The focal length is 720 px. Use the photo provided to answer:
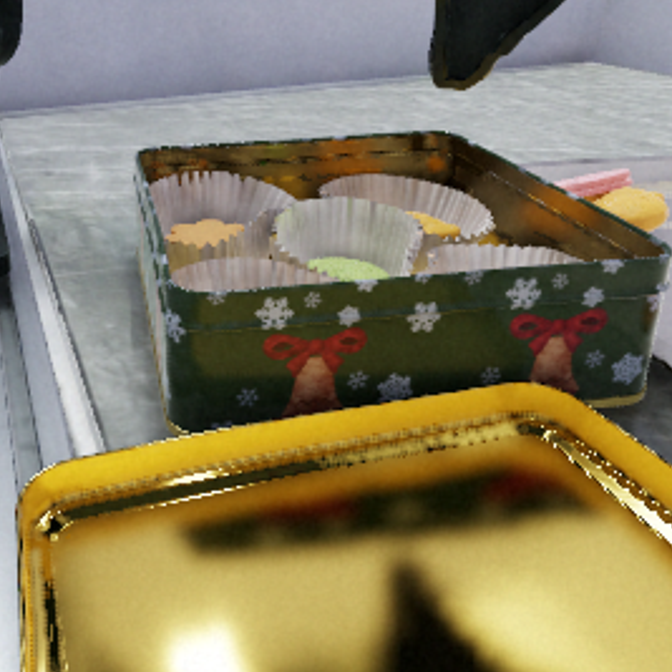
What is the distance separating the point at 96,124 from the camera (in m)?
0.597

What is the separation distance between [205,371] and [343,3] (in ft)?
2.068

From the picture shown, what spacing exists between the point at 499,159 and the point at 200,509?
0.736ft

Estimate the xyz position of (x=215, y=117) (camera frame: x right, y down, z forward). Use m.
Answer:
(-0.111, -0.202, 0.634)

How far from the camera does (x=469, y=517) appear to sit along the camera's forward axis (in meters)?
0.231

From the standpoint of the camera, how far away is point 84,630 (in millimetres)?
180

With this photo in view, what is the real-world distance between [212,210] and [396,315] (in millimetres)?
171

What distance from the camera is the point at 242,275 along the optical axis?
0.302m

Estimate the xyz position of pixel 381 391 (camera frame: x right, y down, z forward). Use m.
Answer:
(0.012, 0.015, 0.255)

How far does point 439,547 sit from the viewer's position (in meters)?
0.219

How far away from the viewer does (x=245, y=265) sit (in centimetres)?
30.2

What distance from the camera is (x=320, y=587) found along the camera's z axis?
202 mm

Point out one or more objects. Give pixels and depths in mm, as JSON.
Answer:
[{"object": "green cookie tin", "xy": [358, 320], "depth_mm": 238}]

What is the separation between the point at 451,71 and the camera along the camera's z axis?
0.712 feet
